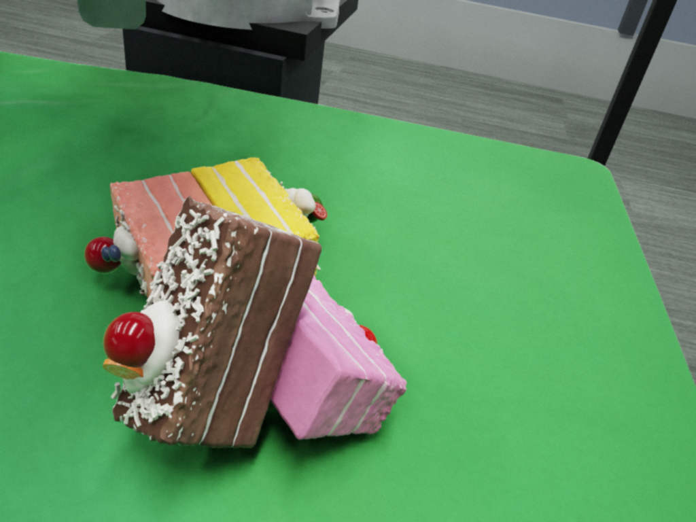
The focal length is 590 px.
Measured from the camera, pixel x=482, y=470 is 7.2 in away.
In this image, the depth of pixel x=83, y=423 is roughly 7.0 in.
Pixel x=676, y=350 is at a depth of 9.6 in.
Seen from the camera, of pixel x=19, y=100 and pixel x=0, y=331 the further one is pixel x=19, y=100.
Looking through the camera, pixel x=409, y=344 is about 8.8 in away.
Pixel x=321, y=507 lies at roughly 6.5 in from the camera.
